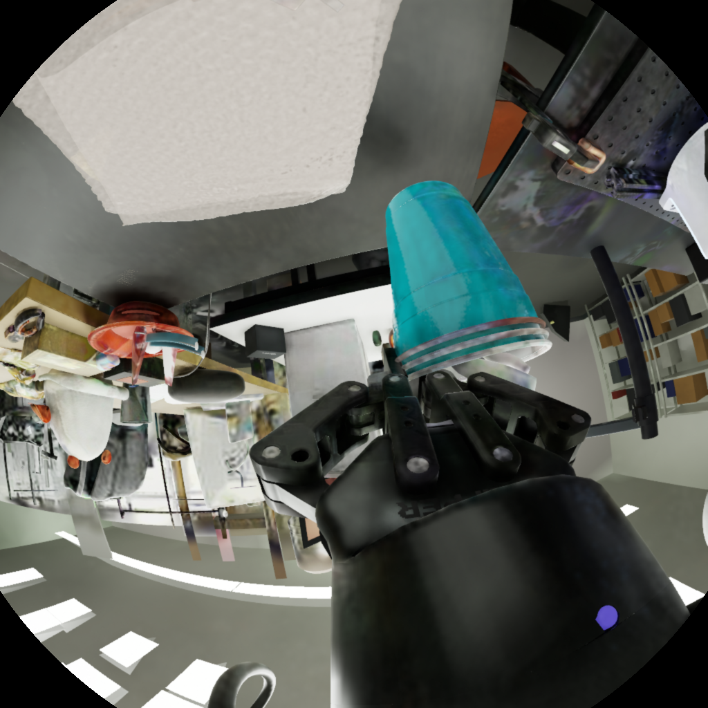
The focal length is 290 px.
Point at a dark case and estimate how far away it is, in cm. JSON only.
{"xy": [195, 384], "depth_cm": 59.9}
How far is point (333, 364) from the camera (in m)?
0.793
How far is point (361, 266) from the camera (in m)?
1.365
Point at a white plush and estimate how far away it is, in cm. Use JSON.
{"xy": [83, 404], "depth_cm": 39.7}
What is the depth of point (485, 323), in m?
0.118
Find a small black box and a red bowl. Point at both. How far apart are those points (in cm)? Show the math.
Small black box: at (266, 339), depth ≈ 74.4 cm
Red bowl: at (103, 338), depth ≈ 31.9 cm
Offset in the image plane ≈ 13.9 cm
Depth offset = 74.4 − 31.9 = 42.5 cm
Total distance = √(offset in the image plane² + depth offset²) = √(13.9² + 42.5²) = 44.7 cm
